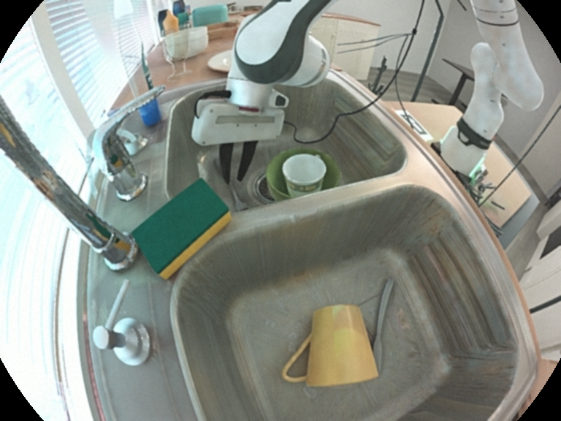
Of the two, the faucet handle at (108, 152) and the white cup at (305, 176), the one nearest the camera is the faucet handle.
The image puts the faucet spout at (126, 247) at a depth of 19.5cm.
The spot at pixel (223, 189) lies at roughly 50.3cm from the camera.
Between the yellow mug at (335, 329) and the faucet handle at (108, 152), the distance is 36.3cm.
